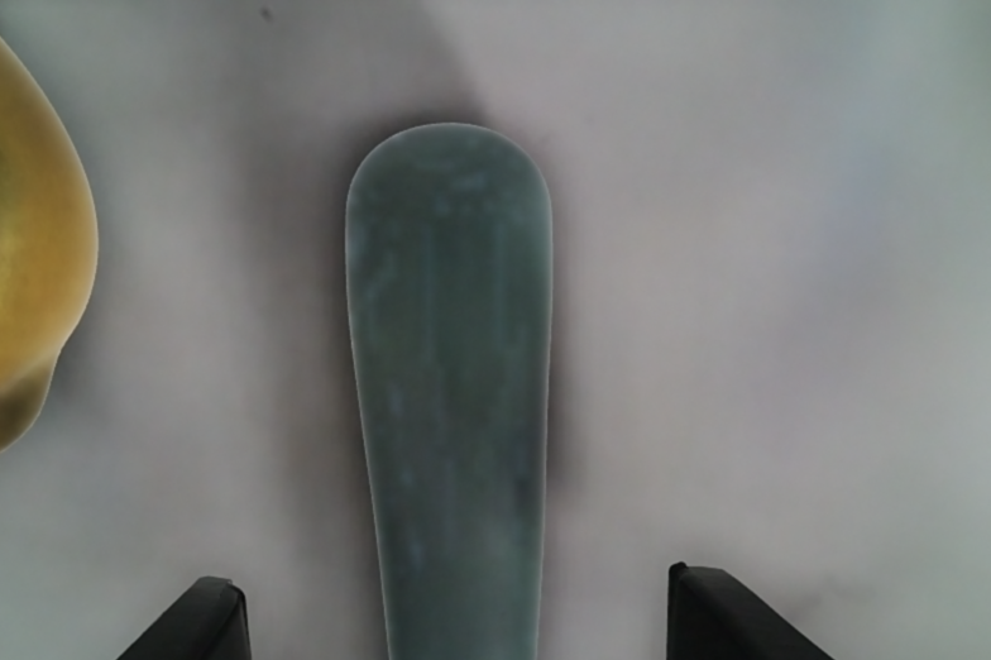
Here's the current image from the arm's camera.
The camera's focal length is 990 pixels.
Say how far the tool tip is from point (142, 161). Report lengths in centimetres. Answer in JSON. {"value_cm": 7.4}
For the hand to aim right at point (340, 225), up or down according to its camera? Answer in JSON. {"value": "up"}
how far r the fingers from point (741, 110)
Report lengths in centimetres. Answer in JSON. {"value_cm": 7.4}
